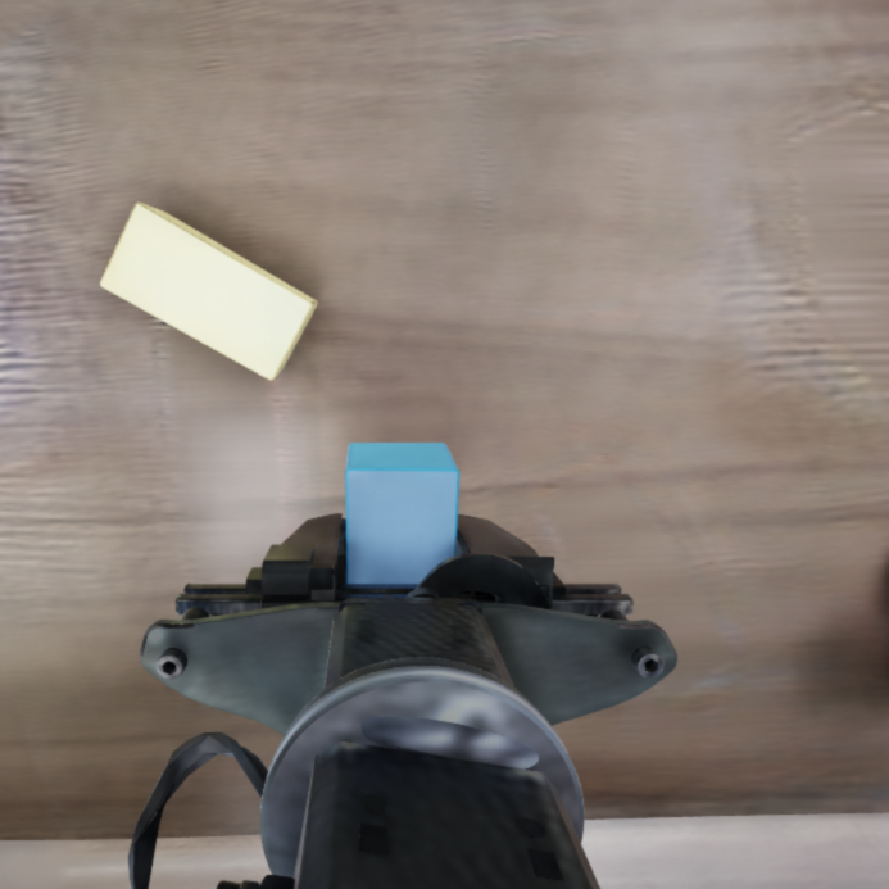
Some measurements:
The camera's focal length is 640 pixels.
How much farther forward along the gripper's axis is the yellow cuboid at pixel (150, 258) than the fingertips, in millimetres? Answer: 25 millimeters forward.
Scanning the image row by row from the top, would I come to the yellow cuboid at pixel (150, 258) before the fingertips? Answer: Yes.
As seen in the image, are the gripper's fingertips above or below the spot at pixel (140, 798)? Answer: Above.
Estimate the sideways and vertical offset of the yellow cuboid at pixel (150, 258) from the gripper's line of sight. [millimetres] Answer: 75 millimeters to the left and 85 millimeters up.
